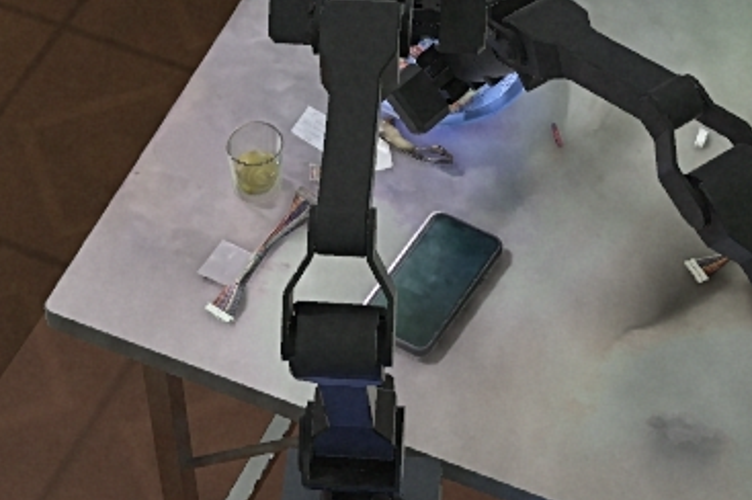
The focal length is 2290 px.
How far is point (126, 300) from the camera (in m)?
2.203
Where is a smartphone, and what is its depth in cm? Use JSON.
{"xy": [449, 242], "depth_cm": 221.2}
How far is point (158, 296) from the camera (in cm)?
220.5
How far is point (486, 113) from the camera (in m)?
2.276
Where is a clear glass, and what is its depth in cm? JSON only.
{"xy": [255, 146], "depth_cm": 227.9}
